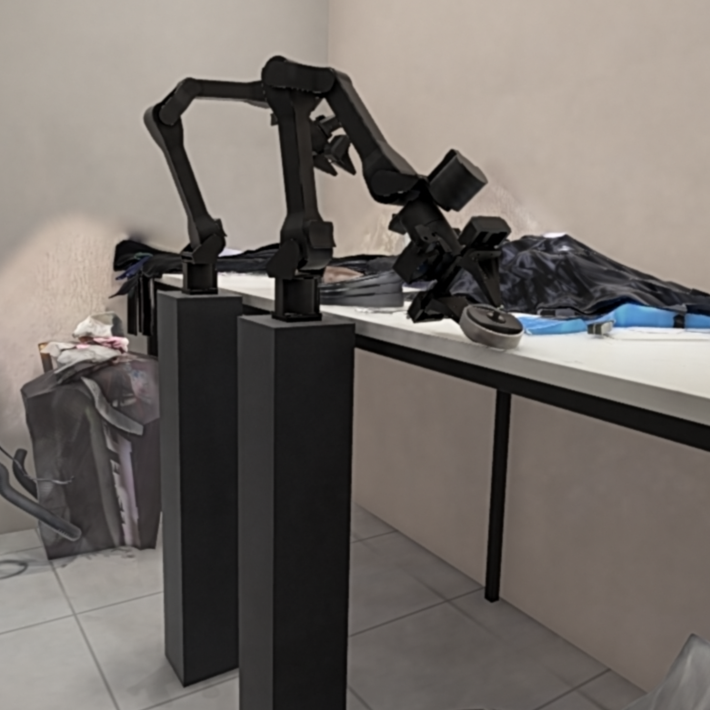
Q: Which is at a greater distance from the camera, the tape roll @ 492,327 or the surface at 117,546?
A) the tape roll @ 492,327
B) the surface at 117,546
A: B
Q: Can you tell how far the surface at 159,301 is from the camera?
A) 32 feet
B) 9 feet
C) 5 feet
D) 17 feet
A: C
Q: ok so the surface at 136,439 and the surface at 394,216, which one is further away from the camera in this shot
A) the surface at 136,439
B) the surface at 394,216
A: A
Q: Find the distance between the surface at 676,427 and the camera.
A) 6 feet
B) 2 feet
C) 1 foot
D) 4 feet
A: B
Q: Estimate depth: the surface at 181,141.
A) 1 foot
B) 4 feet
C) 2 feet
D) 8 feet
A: B
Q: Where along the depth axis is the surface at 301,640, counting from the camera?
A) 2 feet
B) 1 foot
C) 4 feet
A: C
